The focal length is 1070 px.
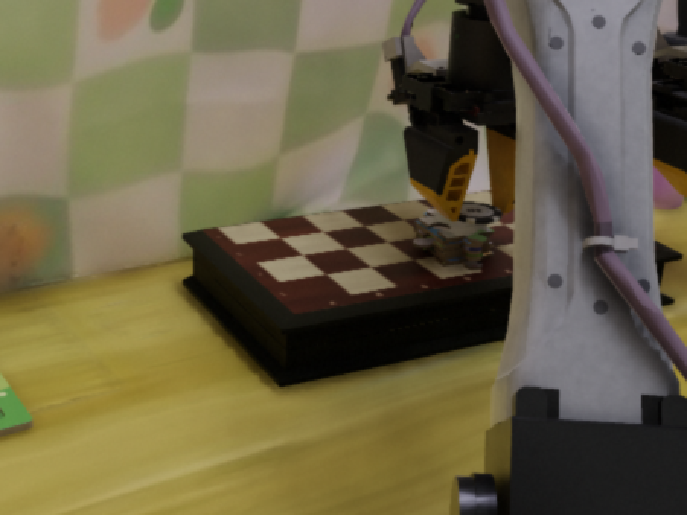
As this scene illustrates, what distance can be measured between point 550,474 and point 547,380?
3.3 centimetres

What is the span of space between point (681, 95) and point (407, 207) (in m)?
0.24

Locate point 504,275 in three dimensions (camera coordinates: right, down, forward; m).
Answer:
(0.117, 0.013, 0.771)

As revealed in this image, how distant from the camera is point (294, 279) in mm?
745

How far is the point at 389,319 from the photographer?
0.73 m

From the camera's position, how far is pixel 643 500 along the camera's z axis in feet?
1.19

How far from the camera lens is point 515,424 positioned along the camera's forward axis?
367 millimetres

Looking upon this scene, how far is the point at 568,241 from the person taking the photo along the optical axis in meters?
0.39

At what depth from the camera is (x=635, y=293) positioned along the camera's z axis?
0.37 metres

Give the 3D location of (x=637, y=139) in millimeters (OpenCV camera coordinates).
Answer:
(111, -44, 399)

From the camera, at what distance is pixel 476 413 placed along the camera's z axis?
0.68m

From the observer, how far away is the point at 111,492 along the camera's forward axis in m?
0.59

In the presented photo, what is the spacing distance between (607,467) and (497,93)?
392mm

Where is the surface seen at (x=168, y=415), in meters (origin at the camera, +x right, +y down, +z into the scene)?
(-0.108, 0.097, 0.662)

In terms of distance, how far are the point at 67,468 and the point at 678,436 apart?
36.5 cm

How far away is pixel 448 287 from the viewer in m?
0.75

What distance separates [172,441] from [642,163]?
13.82 inches
